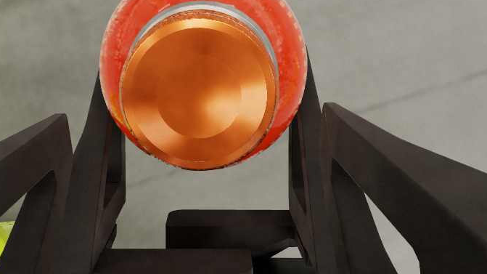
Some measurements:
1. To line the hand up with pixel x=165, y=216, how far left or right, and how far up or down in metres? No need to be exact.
Left 0.04 m, down 0.31 m.
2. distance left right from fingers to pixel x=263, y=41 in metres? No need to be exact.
Right 0.02 m.
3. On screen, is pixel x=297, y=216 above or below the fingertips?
Below.
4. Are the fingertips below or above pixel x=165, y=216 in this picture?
Above.
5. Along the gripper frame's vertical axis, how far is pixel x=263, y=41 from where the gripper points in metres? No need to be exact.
Up 0.01 m.
